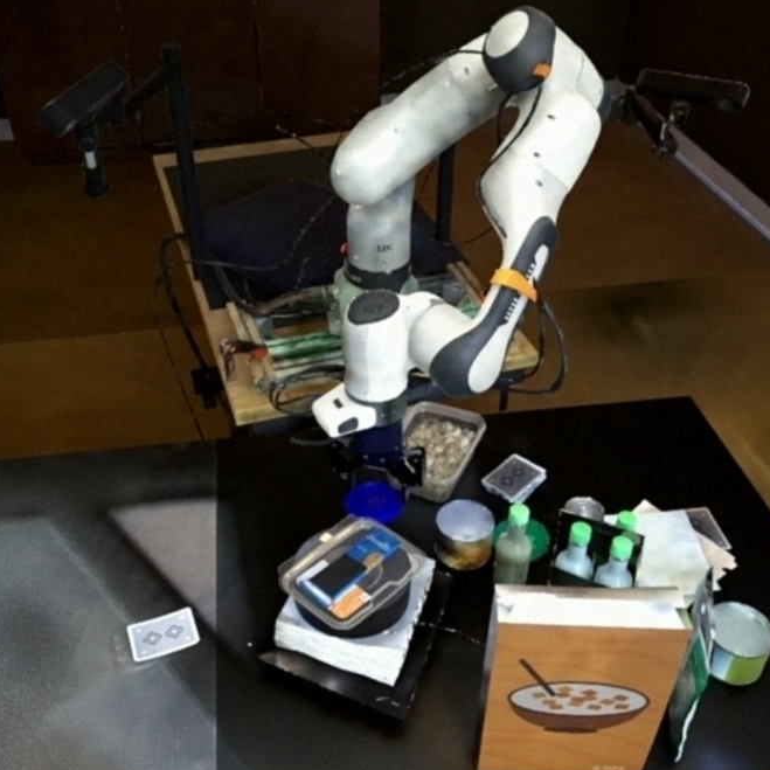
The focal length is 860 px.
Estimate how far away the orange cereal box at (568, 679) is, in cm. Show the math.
True size ≈ 19.9 cm
Edges: (482, 676), (674, 683)
Size in pixels = √((674 − 482)² + (683 − 676)²) = 192 px
Distance = focal length × true size / size in pixels = 860 × 19.9 / 192 = 89.1 cm
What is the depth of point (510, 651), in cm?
88.6
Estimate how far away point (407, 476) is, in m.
1.293
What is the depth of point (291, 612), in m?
1.116
